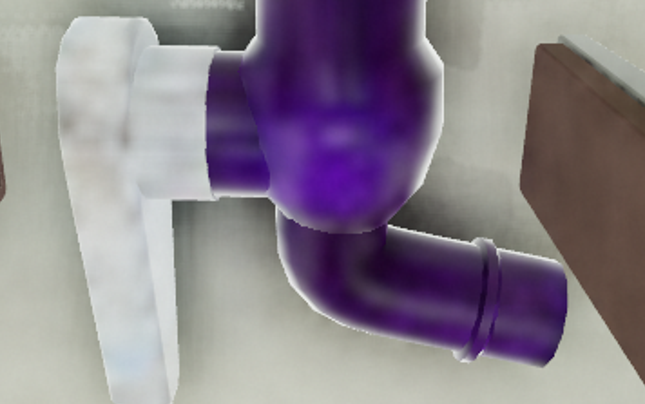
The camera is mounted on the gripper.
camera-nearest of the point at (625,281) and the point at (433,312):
point at (625,281)
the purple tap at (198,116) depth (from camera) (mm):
100
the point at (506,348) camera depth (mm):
116
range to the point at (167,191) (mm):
106
